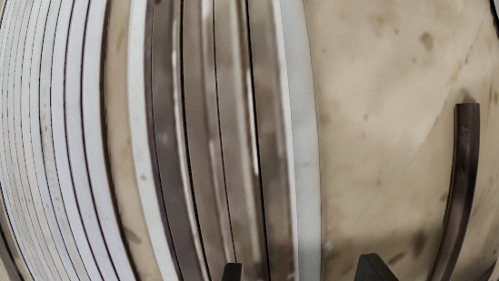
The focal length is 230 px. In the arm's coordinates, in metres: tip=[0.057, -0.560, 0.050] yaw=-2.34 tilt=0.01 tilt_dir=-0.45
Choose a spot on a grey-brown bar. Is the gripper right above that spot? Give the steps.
Grey-brown bar: at (270, 54)
Spot straight below the gripper: (284, 205)
Error right in the picture ≈ -0.010 m
Error up in the picture ≈ 0.100 m
Picture right, in the arm's axes = (cos(yaw), sin(yaw)) = (cos(-2.34), sin(-2.34)) = (-0.696, -0.718)
Picture up, in the arm's axes = (-sin(yaw), cos(yaw)) = (0.718, -0.696)
Move = error right * picture right + error up * picture up = -0.010 * (-0.696, -0.718) + 0.100 * (0.718, -0.696) = (0.079, -0.062) m
New position = tip + move = (0.057, -0.560) + (0.079, -0.062) = (0.136, -0.622) m
Distance to move = sqrt(0.079^2 + (-0.062)^2) = 0.100 m
Lined up (within 0.02 m)? 0.100 >= 0.02, so no
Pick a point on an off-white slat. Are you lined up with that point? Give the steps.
Off-white slat: at (18, 120)
Spot straight below the gripper: (284, 205)
Error right in the picture ≈ -0.283 m
Error up in the picture ≈ 0.055 m
Picture right, in the arm's axes = (cos(yaw), sin(yaw)) = (cos(-2.34), sin(-2.34)) = (-0.696, -0.718)
Picture up, in the arm's axes = (-sin(yaw), cos(yaw)) = (0.718, -0.696)
Move = error right * picture right + error up * picture up = -0.283 * (-0.696, -0.718) + 0.055 * (0.718, -0.696) = (0.236, 0.165) m
New position = tip + move = (0.057, -0.560) + (0.236, 0.165) = (0.293, -0.395) m
Distance to move = sqrt(0.236^2 + 0.165^2) = 0.288 m
Lined up (within 0.02 m)? 0.288 >= 0.02, so no
